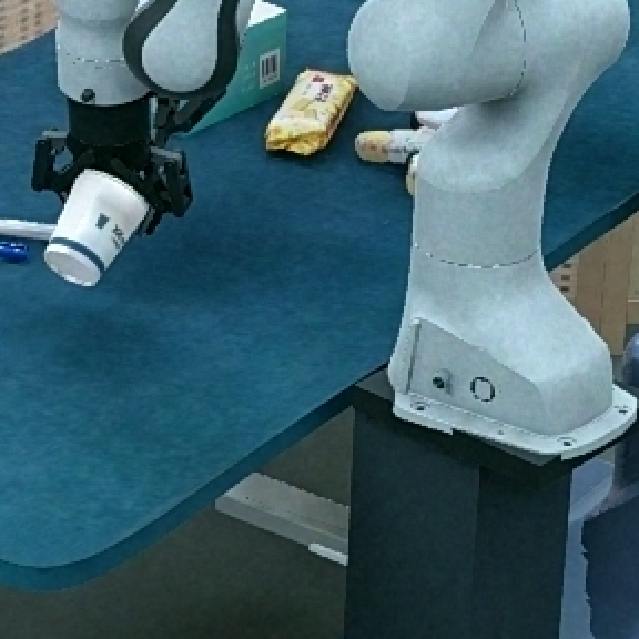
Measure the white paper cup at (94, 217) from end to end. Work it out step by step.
Real size ≈ 10.5 cm
Opposite edges: (55, 272), (121, 182)
Size in pixels = √((121 - 55)² + (272 - 182)²) = 112 px
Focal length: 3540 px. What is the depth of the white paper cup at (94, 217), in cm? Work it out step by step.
Depth = focal length · real size / size in pixels = 3540 · 10.5 / 112 = 331.9 cm
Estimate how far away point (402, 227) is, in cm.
345.0
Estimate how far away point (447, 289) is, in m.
3.043
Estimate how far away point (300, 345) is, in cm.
322.8
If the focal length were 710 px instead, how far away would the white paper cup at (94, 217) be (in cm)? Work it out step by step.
Depth = focal length · real size / size in pixels = 710 · 10.5 / 112 = 66.6 cm
